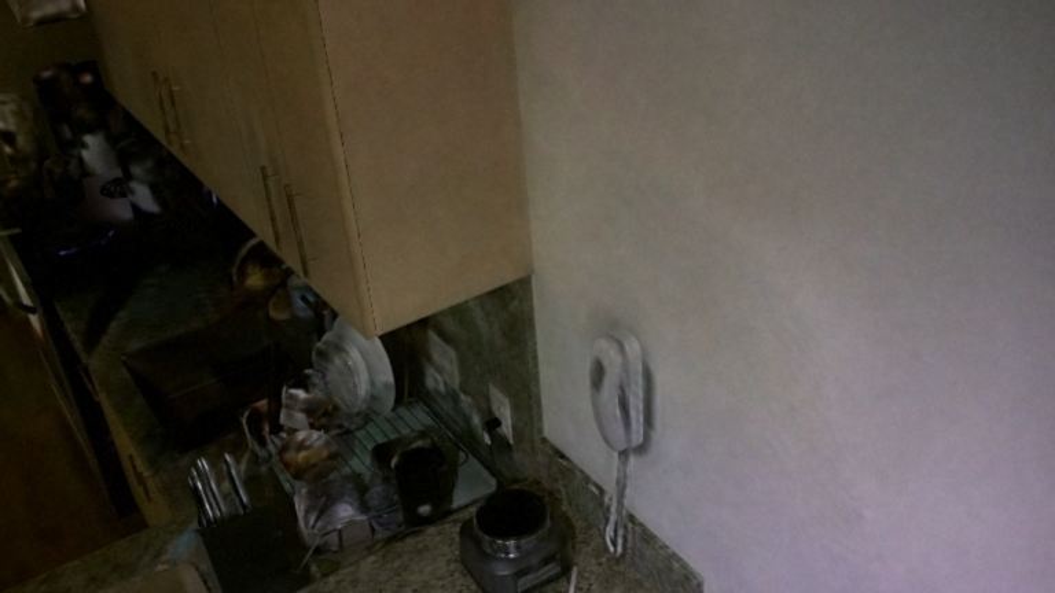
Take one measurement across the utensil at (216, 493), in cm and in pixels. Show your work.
True span ≈ 12.0 cm
Edge pixels: (203, 457), (226, 520)
Span in the image = √((226 − 203)² + (520 − 457)²) = 67 px
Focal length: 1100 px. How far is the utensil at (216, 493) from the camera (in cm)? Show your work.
Distance = focal length × true span ÷ span in the image = 1100 × 12.0 ÷ 67 = 197.0 cm
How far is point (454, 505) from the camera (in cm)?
224.7
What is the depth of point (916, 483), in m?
1.263
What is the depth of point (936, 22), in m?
1.024
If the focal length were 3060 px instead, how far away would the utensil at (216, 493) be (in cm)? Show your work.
Distance = focal length × true span ÷ span in the image = 3060 × 12.0 ÷ 67 = 548.1 cm
